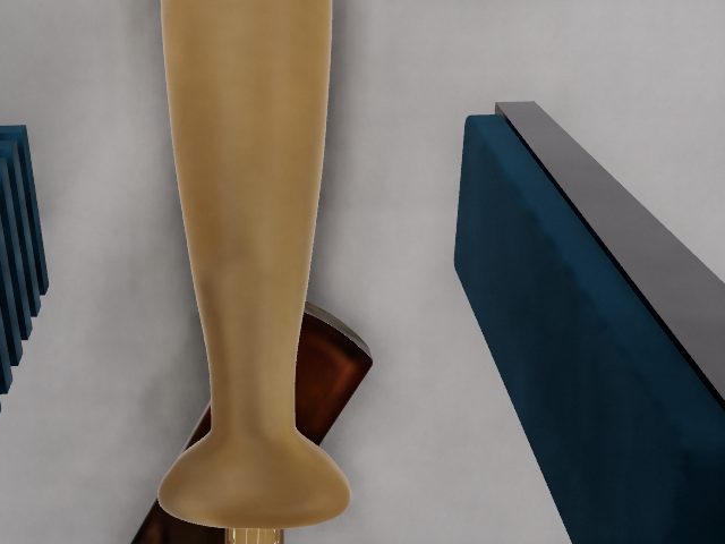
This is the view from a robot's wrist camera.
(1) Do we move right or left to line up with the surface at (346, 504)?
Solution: right
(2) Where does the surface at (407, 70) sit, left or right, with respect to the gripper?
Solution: right
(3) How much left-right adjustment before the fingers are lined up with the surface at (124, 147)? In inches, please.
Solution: 0.7 in left
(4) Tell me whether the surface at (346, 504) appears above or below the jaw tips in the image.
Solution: below
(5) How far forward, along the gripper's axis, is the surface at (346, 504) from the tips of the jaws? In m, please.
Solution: 0.008 m
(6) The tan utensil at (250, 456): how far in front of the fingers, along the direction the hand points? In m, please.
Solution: 0.010 m
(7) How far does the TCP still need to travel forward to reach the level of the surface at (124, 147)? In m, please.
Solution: 0.040 m
